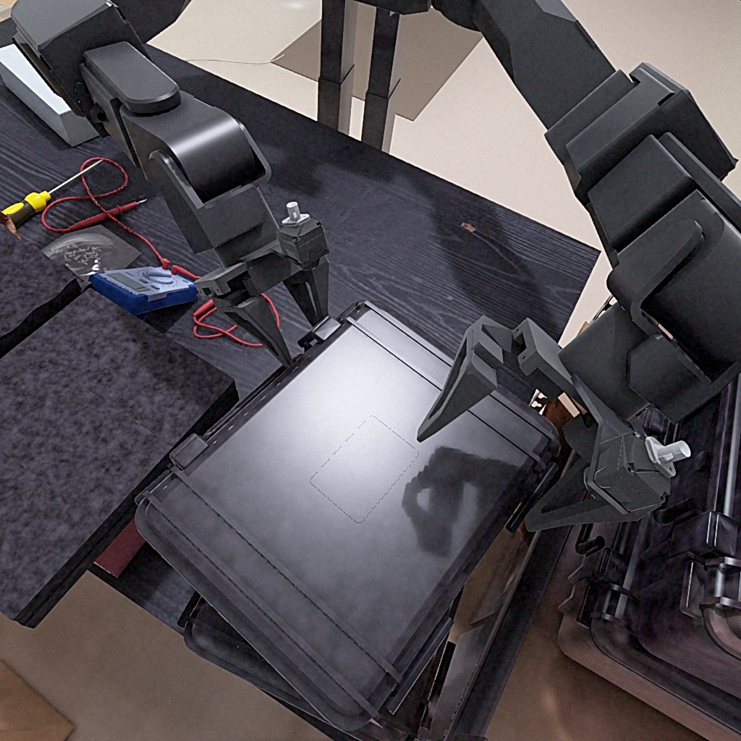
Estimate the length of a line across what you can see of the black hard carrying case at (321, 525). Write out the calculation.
Physical size ≈ 26.2 cm
Edges: (242, 636), (449, 348)
Apparent size = √((449 - 242)² + (636 - 348)²) = 355 px
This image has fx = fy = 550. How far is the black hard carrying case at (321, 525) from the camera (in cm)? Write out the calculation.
Distance from the camera = focal length × physical size / apparent size = 550 × 26.2 / 355 = 40.6 cm
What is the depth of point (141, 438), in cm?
48.3
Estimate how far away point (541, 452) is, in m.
0.431
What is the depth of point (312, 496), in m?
0.391
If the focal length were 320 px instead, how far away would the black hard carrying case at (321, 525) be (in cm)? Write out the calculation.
Distance from the camera = focal length × physical size / apparent size = 320 × 26.2 / 355 = 23.6 cm
